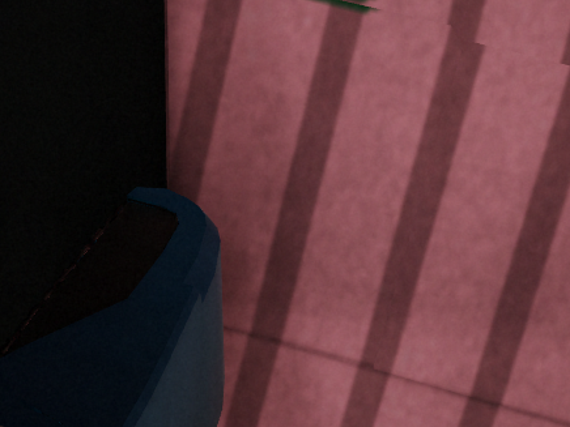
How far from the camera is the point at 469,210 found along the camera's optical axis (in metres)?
0.215

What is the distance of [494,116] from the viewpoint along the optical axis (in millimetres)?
211

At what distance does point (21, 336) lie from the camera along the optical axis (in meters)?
0.130

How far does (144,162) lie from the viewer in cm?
22.7

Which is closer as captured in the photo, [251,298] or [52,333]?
[52,333]

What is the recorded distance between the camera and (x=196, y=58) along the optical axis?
21.5cm

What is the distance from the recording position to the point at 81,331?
13.0cm

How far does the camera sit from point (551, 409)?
0.729 feet

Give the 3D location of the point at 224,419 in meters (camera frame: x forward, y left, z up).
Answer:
(0.231, 0.014, -0.049)

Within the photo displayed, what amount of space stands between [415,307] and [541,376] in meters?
0.033

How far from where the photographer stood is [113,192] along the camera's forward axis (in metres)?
0.229

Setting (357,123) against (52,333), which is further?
(357,123)

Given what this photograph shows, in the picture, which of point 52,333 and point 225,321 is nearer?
point 52,333

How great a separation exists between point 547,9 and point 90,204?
11.1 centimetres

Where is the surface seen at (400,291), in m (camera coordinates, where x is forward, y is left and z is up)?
(0.221, -0.026, -0.018)

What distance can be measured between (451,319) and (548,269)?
2.4cm

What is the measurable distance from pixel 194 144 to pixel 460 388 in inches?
3.24

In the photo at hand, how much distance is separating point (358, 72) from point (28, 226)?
3.38 inches

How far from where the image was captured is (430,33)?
0.209m

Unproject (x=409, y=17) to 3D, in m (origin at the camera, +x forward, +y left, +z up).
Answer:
(0.209, -0.027, 0.042)

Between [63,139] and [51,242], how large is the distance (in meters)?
0.025
